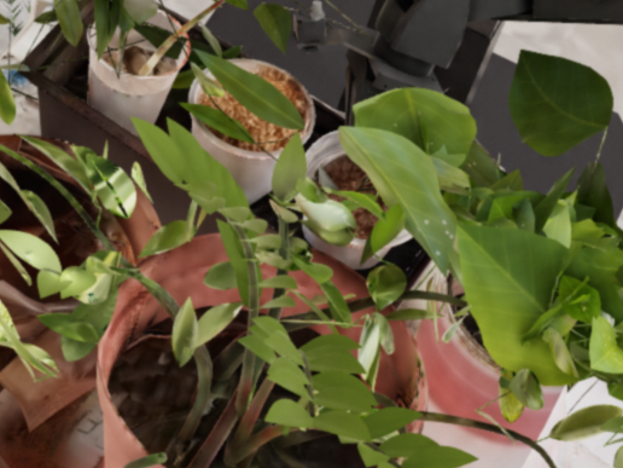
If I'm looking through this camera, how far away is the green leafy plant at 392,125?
Looks like 1.9 metres.

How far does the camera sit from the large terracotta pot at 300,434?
Maybe 1.9 metres.

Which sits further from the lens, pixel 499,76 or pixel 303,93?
pixel 499,76

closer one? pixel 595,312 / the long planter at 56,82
Pixel 595,312 is closer.

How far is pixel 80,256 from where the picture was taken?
Its depth is about 2.1 metres.

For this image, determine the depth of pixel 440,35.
2.0 metres or so.

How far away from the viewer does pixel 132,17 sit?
2.0 metres or so.

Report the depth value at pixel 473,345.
Its depth is about 2.0 metres.

